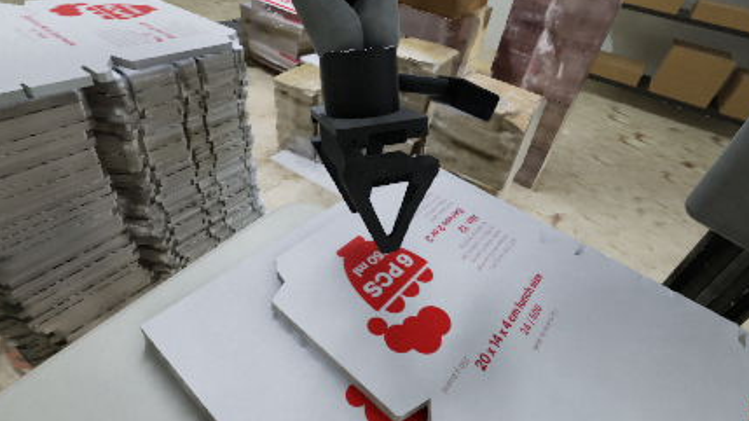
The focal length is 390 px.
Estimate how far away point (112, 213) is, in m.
0.489
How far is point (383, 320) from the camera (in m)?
0.310
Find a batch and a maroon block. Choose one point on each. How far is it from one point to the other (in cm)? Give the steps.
Batch: pixel (208, 60), depth ≈ 50.2 cm
Maroon block: pixel (554, 34), depth ≈ 145.7 cm
Gap in the image plane ≈ 96.0 cm
Depth gap = 145.7 - 50.2 = 95.5 cm
Total distance = sqrt(gap in the image plane^2 + depth gap^2) = sqrt(96.0^2 + 95.5^2) = 135.4 cm
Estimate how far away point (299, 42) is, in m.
2.100
